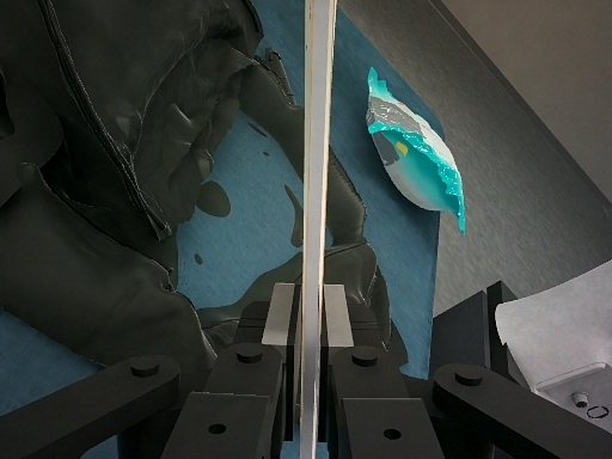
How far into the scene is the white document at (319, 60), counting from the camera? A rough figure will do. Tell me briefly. Looks like 4 inches.
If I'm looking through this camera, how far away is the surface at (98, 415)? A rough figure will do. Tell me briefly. Estimated at 4 inches.
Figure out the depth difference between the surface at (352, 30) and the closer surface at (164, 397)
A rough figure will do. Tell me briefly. 35 inches, approximately.
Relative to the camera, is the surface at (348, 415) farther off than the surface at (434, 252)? nope
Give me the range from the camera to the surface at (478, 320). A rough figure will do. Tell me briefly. Its depth is about 29 inches.
